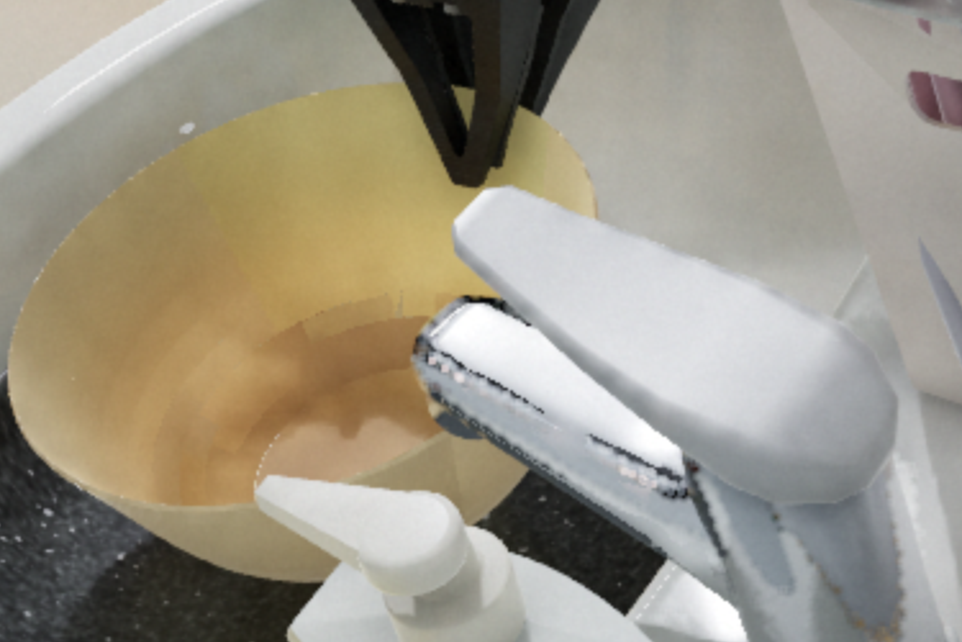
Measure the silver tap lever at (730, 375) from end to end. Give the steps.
Real span ≈ 10.8 cm
Endpoints: (451, 236), (892, 456)
Apparent span = √((892 − 451)² + (456 − 236)²) = 493 px
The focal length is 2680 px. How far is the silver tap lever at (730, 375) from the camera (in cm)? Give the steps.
Depth = focal length × real span / apparent span = 2680 × 10.8 / 493 = 58.7 cm
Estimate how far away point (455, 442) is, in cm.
70.1
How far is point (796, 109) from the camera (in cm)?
86.4
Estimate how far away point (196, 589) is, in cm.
80.2
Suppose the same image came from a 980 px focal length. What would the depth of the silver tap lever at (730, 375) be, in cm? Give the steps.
Depth = focal length × real span / apparent span = 980 × 10.8 / 493 = 21.5 cm
